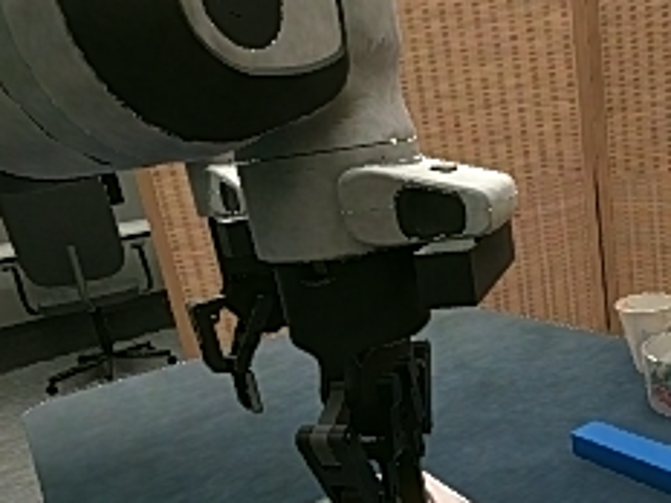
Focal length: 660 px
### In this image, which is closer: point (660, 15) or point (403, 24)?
Point (660, 15).

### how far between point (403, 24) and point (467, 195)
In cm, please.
About 124.3 cm.

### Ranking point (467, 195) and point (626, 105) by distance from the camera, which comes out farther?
Point (626, 105).

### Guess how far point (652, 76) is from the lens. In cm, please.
About 116.0 cm.

